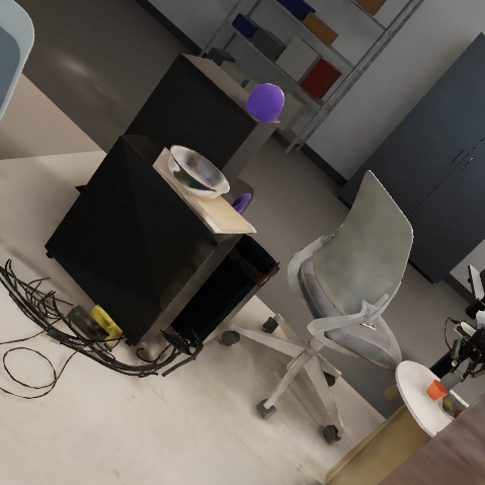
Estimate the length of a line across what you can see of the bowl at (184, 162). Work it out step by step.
True span: about 20.5 cm
Edges: (170, 154), (222, 193)
Apparent span = sqrt((222 - 170)^2 + (193 - 154)^2) = 65 px
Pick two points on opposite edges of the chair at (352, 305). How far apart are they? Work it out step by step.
True span: about 83.6 cm
Edges: (258, 411), (413, 238)
Apparent span = sqrt((413 - 258)^2 + (411 - 238)^2) = 232 px
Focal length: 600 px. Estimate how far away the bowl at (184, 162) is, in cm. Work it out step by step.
Depth = focal length * true span / apparent span = 600 * 20.5 / 65 = 189.2 cm
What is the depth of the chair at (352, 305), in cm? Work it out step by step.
Depth = focal length * true span / apparent span = 600 * 83.6 / 232 = 216.2 cm
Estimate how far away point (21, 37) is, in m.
1.099
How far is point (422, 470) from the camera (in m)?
1.687
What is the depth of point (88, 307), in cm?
202.5
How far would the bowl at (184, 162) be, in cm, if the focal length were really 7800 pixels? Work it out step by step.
Depth = focal length * true span / apparent span = 7800 * 20.5 / 65 = 2460.0 cm
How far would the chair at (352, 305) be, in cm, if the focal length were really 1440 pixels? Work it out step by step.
Depth = focal length * true span / apparent span = 1440 * 83.6 / 232 = 518.9 cm
